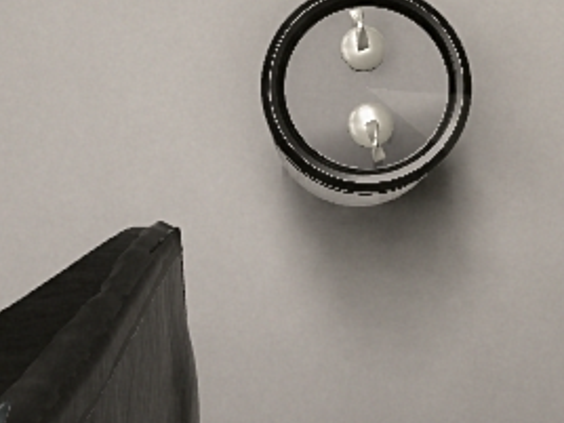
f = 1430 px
**Question:** Which sits further from the lens, the black cylindrical capacitor seen at column 367, row 97 or the spot at pixel column 560, row 53? Use a full sentence.
**Answer:** Comparing the black cylindrical capacitor seen at column 367, row 97 and the spot at pixel column 560, row 53, the more distant object is the spot at pixel column 560, row 53.

**Question:** In this picture, how far from the camera is the spot at pixel column 392, row 160? Use a full sentence.
**Answer:** The range from the camera to the spot at pixel column 392, row 160 is 18.8 cm.

**Question:** What's the distance from my viewpoint to the spot at pixel column 323, row 205? Use a full sentence.
**Answer:** The spot at pixel column 323, row 205 is at a depth of 23.1 cm.

**Question:** Estimate the distance between the camera and the spot at pixel column 440, row 238. Use a full sentence.
**Answer:** The camera's distance to the spot at pixel column 440, row 238 comes out to 23.0 cm.

**Question:** Compare the spot at pixel column 415, row 264 with the spot at pixel column 274, row 112: which one is closer to the camera? Use a full sentence.
**Answer:** Comparing the spot at pixel column 415, row 264 and the spot at pixel column 274, row 112, the smaller distance from the camera belongs to the spot at pixel column 274, row 112.

